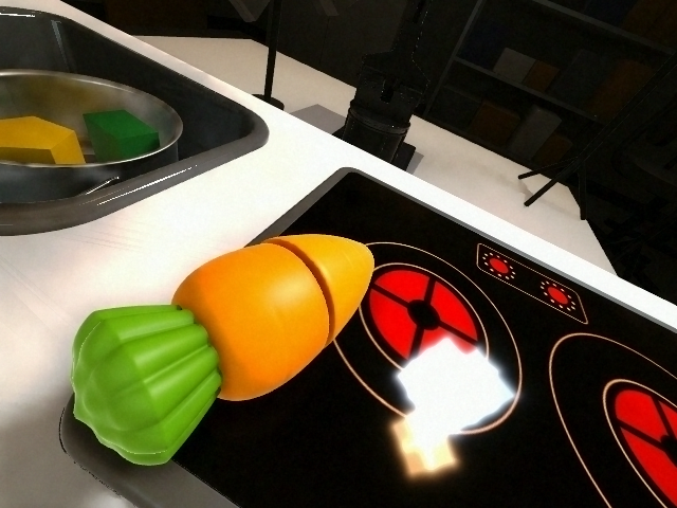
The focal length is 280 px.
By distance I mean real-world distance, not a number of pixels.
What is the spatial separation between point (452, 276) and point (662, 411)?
10.5 centimetres

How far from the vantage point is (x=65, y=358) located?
77 millimetres

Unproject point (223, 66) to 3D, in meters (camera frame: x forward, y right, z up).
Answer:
(0.672, -0.276, 0.452)

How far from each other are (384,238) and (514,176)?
75.9 cm

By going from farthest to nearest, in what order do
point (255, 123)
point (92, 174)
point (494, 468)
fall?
1. point (255, 123)
2. point (92, 174)
3. point (494, 468)

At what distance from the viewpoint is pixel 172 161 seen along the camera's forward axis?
0.626 feet

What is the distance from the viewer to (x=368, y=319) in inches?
4.43

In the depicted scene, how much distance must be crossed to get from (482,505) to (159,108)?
0.923 feet

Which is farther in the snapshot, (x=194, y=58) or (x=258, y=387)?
(x=194, y=58)

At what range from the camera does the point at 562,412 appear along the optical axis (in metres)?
0.109

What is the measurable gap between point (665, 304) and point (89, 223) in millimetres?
357

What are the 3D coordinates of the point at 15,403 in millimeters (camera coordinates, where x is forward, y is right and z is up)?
(68, -79, -36)

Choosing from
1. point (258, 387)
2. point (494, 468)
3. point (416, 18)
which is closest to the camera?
point (258, 387)

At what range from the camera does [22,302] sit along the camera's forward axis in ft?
0.275

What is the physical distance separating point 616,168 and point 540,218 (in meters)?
1.249

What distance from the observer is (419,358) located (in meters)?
0.107

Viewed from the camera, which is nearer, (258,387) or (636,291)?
(258,387)

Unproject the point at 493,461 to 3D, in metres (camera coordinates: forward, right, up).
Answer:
(0.088, 0.049, -0.065)

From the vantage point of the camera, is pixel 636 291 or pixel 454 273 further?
pixel 636 291

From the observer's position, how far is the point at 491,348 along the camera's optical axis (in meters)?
0.121

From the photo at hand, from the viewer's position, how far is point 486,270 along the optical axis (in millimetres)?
162

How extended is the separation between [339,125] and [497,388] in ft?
1.960

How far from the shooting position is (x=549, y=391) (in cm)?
11.4
